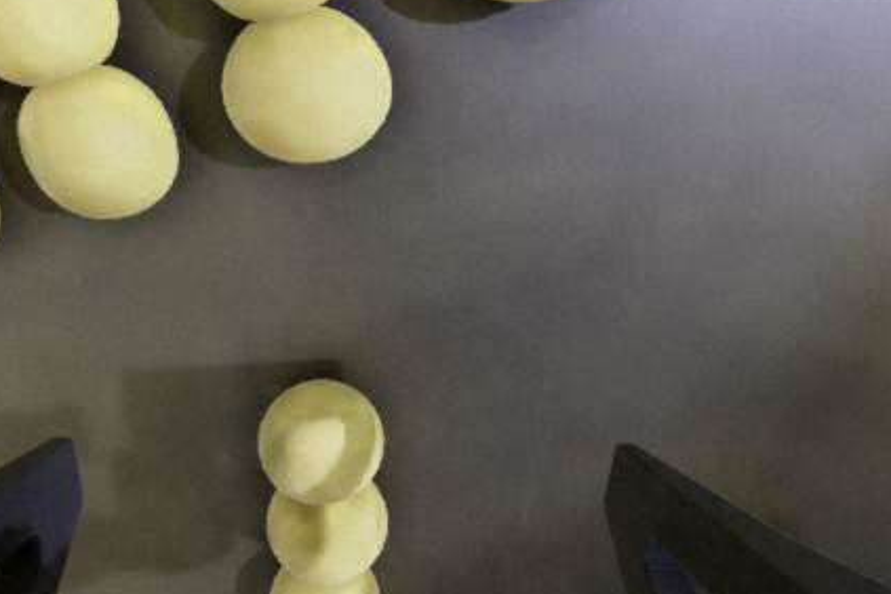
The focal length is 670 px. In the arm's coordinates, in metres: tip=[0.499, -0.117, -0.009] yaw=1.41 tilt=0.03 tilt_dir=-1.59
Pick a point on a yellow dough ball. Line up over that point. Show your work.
Yellow dough ball: at (331, 449)
Going straight down, the gripper lands at: (354, 287)
Error right in the image ≈ -0.004 m
Error up in the image ≈ -0.032 m
Image right, in the arm's axes = (cos(yaw), sin(yaw)) = (cos(1.41), sin(1.41)) = (0.160, 0.987)
Image up, in the arm's axes = (-sin(yaw), cos(yaw)) = (-0.987, 0.160)
Move = error right * image right + error up * image up = -0.004 * (0.160, 0.987) + (-0.032) * (-0.987, 0.160) = (0.031, -0.009) m
New position = tip + move = (0.499, -0.117) + (0.031, -0.009) = (0.530, -0.126) m
Distance to move = sqrt(0.031^2 + (-0.009)^2) = 0.032 m
Lined up before the move (within 0.02 m)? 0.032 >= 0.02, so no
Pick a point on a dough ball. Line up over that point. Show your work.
Dough ball: at (70, 5)
Going straight down, the gripper lands at: (354, 287)
Error right in the image ≈ -0.053 m
Error up in the image ≈ 0.069 m
Image right, in the arm's axes = (cos(yaw), sin(yaw)) = (cos(1.41), sin(1.41)) = (0.160, 0.987)
Image up, in the arm's axes = (-sin(yaw), cos(yaw)) = (-0.987, 0.160)
Move = error right * image right + error up * image up = -0.053 * (0.160, 0.987) + 0.069 * (-0.987, 0.160) = (-0.077, -0.041) m
New position = tip + move = (0.499, -0.117) + (-0.077, -0.041) = (0.422, -0.158) m
Distance to move = sqrt((-0.077)^2 + (-0.041)^2) = 0.087 m
Lined up before the move (within 0.02 m)? 0.087 >= 0.02, so no
